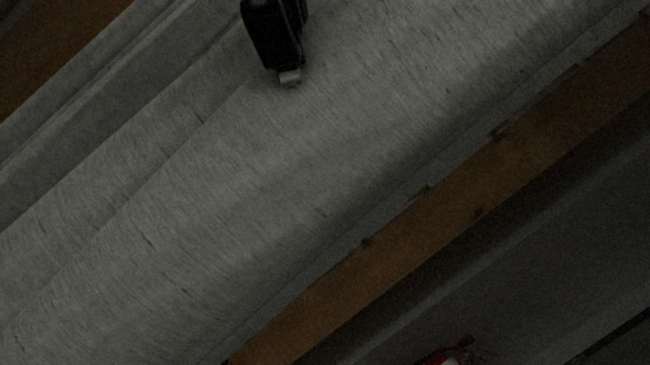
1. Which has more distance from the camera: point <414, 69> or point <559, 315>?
It would be point <559, 315>.
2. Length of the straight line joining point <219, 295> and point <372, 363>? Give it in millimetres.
About 1901 millimetres.
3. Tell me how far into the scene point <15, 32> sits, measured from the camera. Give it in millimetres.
2235 millimetres, roughly.
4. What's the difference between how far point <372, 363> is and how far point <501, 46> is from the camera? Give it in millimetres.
By about 1904 millimetres.
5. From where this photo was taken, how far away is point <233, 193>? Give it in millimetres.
Point <233, 193> sits about 575 millimetres away.
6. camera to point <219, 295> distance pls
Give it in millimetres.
Approximately 602 millimetres.
